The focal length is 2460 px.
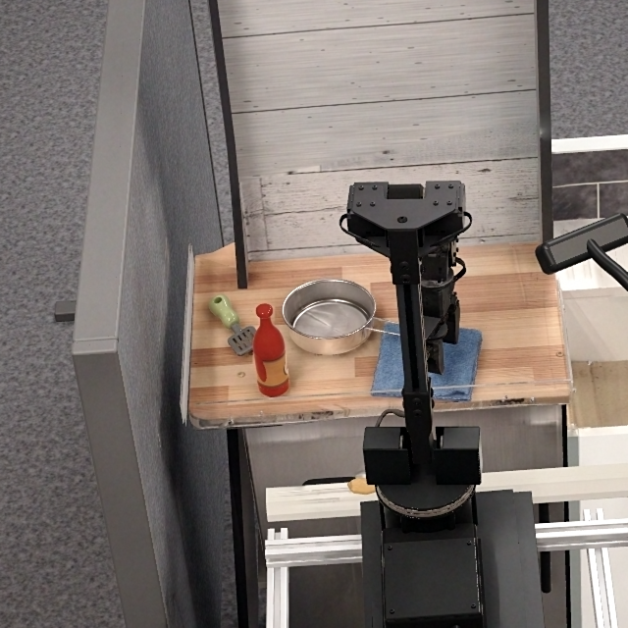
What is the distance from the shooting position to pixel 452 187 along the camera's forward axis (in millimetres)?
2183

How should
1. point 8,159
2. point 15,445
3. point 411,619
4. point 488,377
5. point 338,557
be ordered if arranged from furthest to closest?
point 8,159 > point 15,445 > point 488,377 > point 338,557 > point 411,619

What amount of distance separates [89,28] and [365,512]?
194.0cm

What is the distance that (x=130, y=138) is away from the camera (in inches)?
100.27

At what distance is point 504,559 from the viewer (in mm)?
2367

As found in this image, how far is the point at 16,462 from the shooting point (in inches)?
134.10

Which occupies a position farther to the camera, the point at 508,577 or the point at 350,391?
the point at 350,391

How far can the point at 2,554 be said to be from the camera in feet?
10.744

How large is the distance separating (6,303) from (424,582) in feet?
4.948

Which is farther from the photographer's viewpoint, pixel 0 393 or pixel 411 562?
pixel 0 393

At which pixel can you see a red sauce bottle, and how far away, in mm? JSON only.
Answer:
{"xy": [273, 345], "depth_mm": 2534}

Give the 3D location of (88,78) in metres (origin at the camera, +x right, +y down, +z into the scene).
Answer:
(-0.374, -0.390, 4.084)

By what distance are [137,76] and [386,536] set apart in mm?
605

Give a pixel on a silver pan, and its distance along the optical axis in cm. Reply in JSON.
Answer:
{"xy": [329, 321], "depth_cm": 266.0}

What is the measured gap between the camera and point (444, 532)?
2.341 m

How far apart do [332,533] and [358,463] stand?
111 mm

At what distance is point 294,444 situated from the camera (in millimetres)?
2618

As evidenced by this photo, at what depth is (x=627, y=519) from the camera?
2.402 meters

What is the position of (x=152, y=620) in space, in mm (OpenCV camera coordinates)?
(-167, 318, 2546)
